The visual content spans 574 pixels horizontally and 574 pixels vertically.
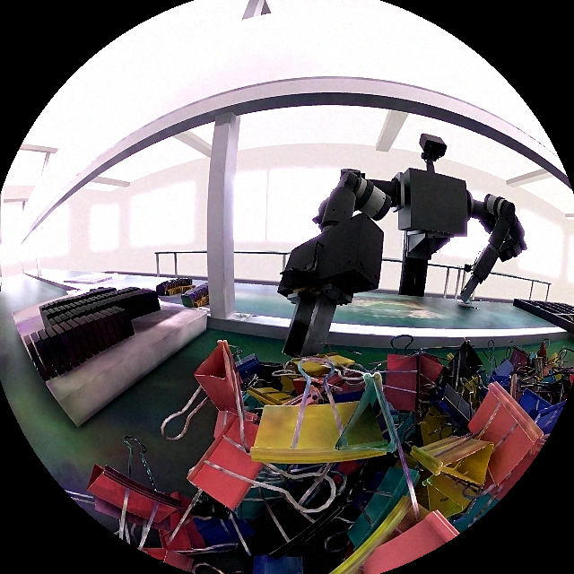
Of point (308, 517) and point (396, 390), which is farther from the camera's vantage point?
point (396, 390)

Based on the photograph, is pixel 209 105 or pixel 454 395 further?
pixel 209 105

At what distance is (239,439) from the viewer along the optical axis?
77 millimetres

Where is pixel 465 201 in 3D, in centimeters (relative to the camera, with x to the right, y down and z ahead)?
(74.3, -35.8, 58.9)

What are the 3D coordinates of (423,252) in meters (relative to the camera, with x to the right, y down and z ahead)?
(0.681, -0.172, 0.871)

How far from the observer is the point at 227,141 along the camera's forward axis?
0.30 m

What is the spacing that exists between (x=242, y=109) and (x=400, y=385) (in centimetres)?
46.1

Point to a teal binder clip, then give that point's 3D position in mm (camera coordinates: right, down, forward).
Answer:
[368,378], at (25, 29, 57)

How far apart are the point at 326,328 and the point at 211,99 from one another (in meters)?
0.46

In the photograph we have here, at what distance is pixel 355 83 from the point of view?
21.2 centimetres

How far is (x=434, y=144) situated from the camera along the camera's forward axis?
0.56 meters

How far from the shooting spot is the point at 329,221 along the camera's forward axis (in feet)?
0.97

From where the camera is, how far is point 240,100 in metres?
0.26

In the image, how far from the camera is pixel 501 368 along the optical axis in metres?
0.13

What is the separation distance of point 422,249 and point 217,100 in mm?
1023

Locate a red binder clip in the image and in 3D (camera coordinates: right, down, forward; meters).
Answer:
[407, 373], at (0.088, 0.063, 0.124)

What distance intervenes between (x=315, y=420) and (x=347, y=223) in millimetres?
227

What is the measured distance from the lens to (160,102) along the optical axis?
11.40 inches

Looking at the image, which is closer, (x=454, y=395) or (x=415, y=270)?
(x=454, y=395)
